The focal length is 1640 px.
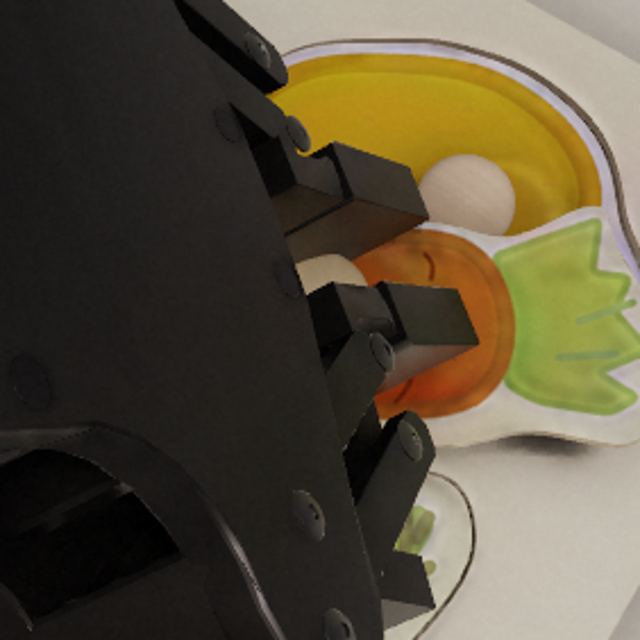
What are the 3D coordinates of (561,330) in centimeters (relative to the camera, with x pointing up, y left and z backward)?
(-0.1, -3.0, -20.0)

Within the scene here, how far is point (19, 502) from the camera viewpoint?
131 mm

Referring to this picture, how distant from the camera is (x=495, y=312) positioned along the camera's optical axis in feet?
0.66

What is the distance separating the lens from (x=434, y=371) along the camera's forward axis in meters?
0.20

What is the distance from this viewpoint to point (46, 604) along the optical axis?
13.3 centimetres

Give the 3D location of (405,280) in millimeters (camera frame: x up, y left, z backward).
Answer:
(5, -11, -203)

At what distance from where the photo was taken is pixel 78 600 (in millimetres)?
129

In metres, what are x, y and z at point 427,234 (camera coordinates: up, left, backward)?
(0.011, -0.014, -0.204)

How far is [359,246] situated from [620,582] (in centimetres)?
5.8

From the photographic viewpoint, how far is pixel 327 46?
23.3 cm

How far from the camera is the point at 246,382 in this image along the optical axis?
0.13 m

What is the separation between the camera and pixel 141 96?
0.14 m

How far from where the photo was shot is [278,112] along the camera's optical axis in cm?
17.7
